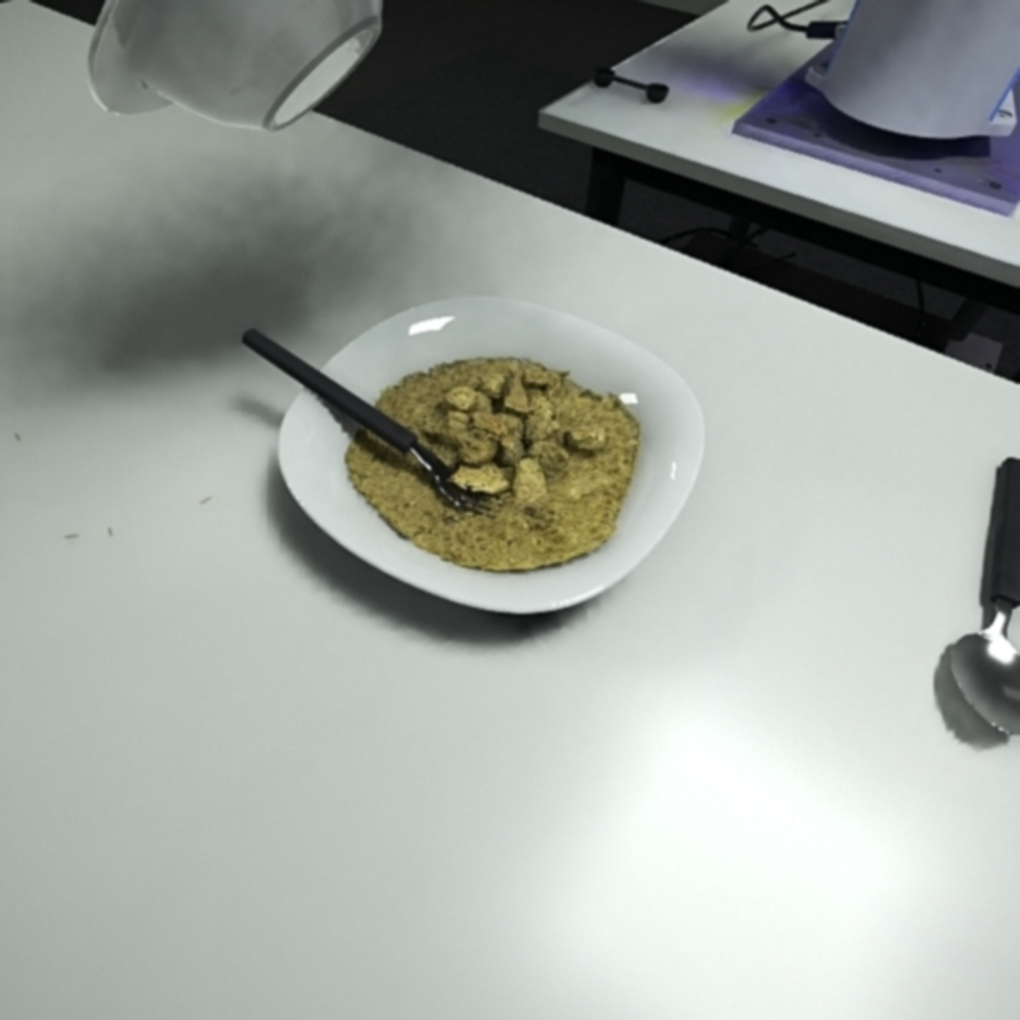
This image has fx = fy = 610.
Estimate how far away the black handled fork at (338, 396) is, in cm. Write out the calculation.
Physical size ≈ 17.1 cm
Edges: (250, 329), (497, 516)
Apparent size = √((497 − 250)² + (516 − 329)²) = 310 px
Distance from the camera = focal length × physical size / apparent size = 610 × 17.1 / 310 = 33.6 cm
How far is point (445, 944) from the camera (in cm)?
22.3
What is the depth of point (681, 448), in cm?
32.4
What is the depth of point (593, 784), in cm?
25.8
